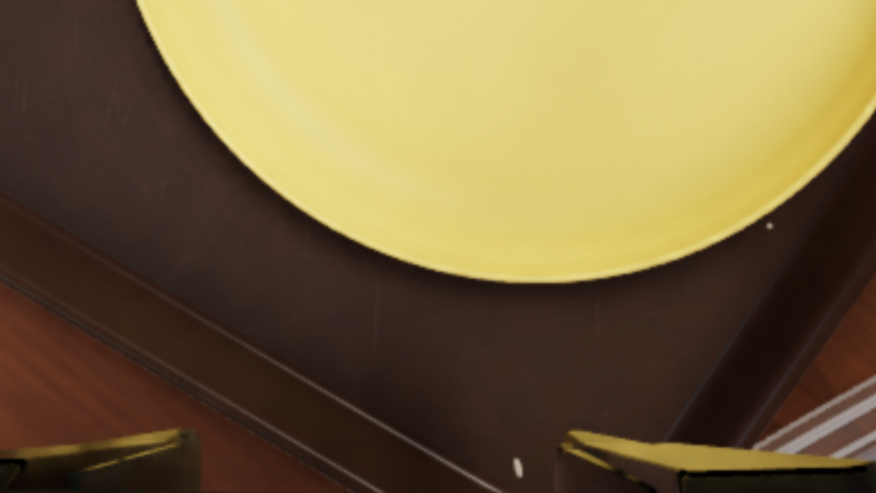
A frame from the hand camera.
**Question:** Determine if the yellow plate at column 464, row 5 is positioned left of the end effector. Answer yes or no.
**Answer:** no

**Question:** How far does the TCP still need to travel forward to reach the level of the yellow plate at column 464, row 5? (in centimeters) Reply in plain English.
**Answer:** Along where the gripper points, the separation between its tips and the yellow plate at column 464, row 5 is 14.2 cm.

